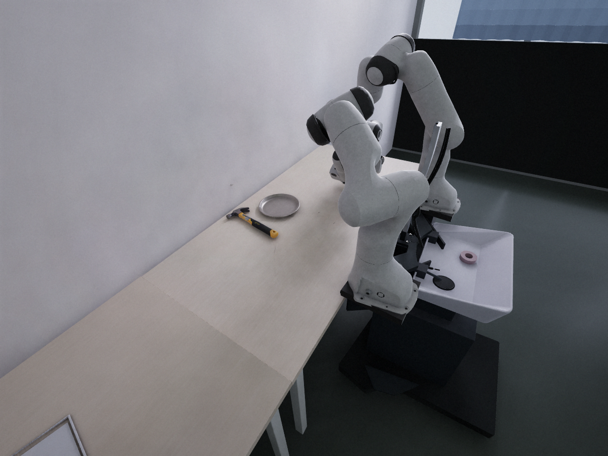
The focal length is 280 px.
- please estimate depth for the surface at <588, 446>
(Unit: meters) Answer in JSON.
- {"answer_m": 1.231}
- Depth reading at the silver metal plate at <266, 207> (meters)? Answer in JSON.
- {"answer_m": 1.405}
- Compute the depth of the surface at <283, 89> in camera coordinates. (Unit: meters) Answer in JSON.
- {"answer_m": 1.446}
- Where along the depth axis is the surface at <234, 379>, counting from the camera (meters)? Answer in JSON.
- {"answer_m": 0.769}
- Along the camera's optical axis, how much farther is the surface at <388, 157> than the surface at <188, 58> (meters)? Answer in JSON.
- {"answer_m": 0.824}
- What's the range from the camera to the surface at <346, 195> (meters)? Answer in JSON.
- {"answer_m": 0.678}
